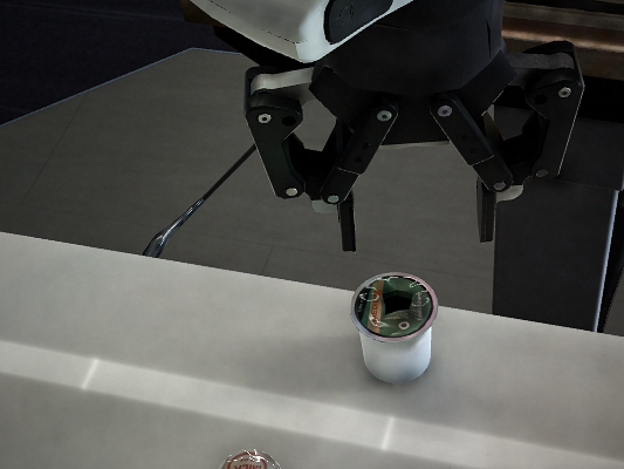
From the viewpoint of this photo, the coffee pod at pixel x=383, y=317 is 0.591 m away.
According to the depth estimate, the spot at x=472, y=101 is 0.465 m from the camera.
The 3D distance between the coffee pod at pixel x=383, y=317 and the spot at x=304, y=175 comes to 0.120 m.
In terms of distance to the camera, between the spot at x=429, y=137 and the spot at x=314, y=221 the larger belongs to the spot at x=314, y=221.
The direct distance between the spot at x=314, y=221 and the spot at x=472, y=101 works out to 1.394 m.
